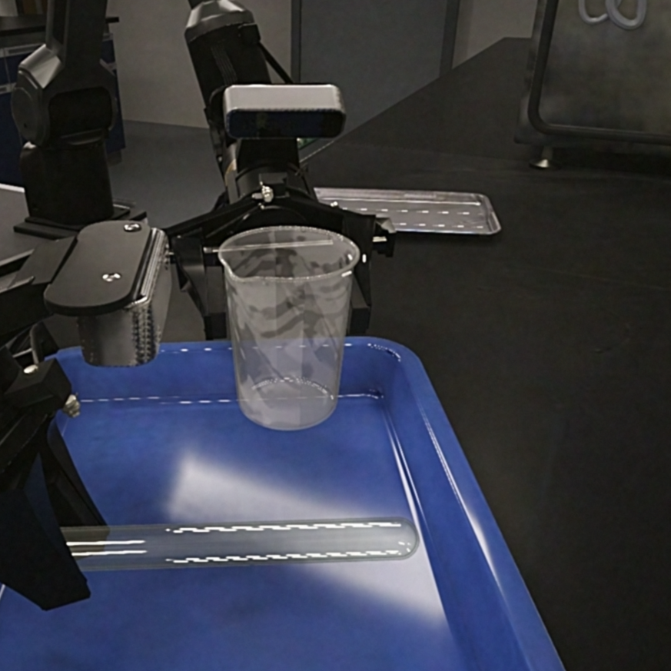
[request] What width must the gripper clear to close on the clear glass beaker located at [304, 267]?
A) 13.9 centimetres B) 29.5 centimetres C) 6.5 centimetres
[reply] C
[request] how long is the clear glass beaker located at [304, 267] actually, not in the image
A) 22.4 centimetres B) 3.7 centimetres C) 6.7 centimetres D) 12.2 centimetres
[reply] D
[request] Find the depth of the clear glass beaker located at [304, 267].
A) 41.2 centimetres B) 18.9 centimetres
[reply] A
